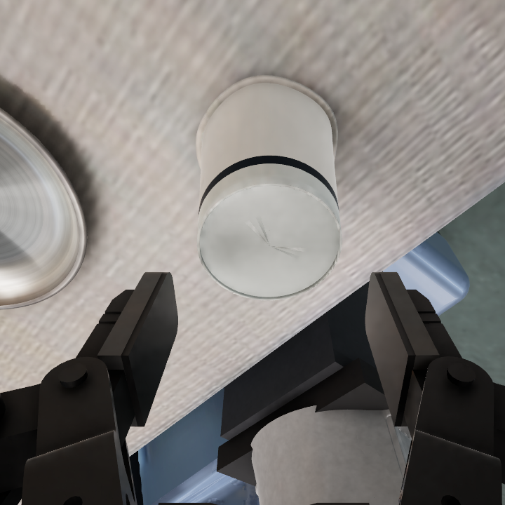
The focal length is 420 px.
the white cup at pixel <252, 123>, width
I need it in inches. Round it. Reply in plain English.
A gripper closing on the white cup at pixel <252, 123> needs an opening of about 2 in.
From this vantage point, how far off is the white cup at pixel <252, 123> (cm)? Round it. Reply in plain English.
The range from the camera to the white cup at pixel <252, 123> is 16 cm.
